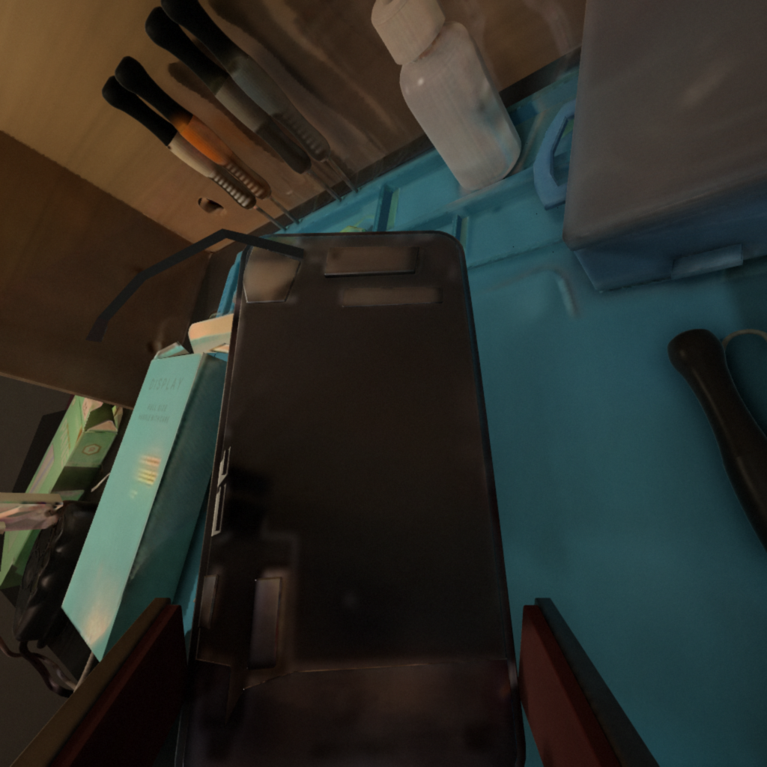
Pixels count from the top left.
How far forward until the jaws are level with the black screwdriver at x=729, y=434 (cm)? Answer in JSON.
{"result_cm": 2.8}
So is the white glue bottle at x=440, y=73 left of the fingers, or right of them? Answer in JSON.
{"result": "right"}
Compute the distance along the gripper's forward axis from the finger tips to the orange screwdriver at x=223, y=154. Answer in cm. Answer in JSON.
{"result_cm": 21.7}
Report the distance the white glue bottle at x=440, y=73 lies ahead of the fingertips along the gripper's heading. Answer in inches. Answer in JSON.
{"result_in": 4.3}
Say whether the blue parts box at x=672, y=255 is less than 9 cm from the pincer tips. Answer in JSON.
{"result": false}
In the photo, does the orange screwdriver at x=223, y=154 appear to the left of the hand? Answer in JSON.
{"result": true}
